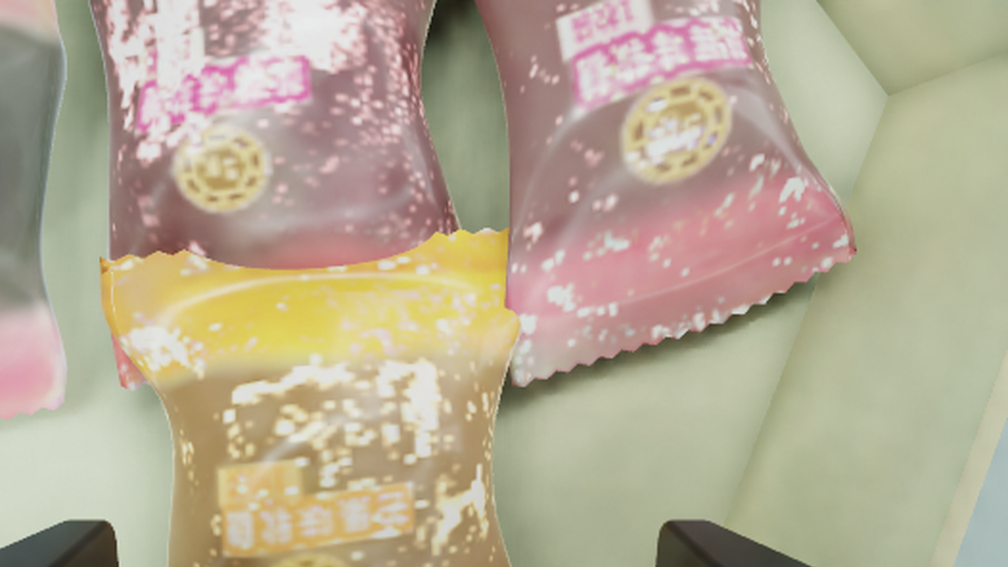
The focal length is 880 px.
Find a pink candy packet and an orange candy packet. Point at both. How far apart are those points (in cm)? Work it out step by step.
Pink candy packet: pixel (681, 163), depth ≈ 11.2 cm
Orange candy packet: pixel (391, 397), depth ≈ 10.7 cm
Offset in the image plane ≈ 4.7 cm
Depth offset = 11.2 - 10.7 = 0.5 cm
Total distance = √(offset in the image plane² + depth offset²) = √(4.7² + 0.5²) = 4.7 cm
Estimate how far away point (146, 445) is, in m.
0.13
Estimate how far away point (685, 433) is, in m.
0.14
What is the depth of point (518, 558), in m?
0.13
